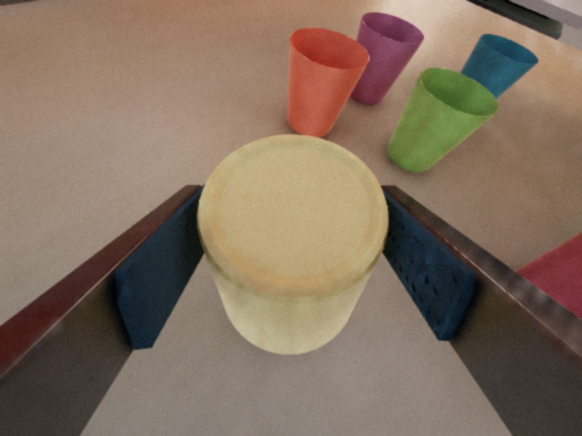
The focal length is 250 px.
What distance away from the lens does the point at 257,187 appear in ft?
0.237

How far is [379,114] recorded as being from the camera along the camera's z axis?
336 mm

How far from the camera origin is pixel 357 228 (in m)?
0.066

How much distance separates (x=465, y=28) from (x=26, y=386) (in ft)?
2.844

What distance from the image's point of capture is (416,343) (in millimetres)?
183

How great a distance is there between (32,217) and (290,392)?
0.718ft

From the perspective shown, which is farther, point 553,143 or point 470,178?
point 553,143

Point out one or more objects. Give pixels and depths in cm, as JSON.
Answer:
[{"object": "green plastic cup", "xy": [416, 149], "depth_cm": 25.5}, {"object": "orange-red plastic cup", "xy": [314, 83], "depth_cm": 22.5}, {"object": "yellow plastic cup", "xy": [312, 232], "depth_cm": 6.6}]

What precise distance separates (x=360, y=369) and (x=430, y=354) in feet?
0.181

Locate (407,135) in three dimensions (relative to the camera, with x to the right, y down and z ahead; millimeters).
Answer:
(118, -84, 254)

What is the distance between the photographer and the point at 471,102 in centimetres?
25.4

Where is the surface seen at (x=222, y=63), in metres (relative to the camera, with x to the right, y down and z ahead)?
(-0.092, -0.208, 0.336)

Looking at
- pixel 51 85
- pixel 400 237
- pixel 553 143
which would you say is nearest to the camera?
pixel 400 237

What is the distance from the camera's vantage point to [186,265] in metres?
0.071

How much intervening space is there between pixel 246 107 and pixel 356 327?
0.848 ft

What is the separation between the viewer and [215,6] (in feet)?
1.395

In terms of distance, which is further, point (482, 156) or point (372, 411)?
point (482, 156)

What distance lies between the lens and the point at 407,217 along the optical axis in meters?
0.068
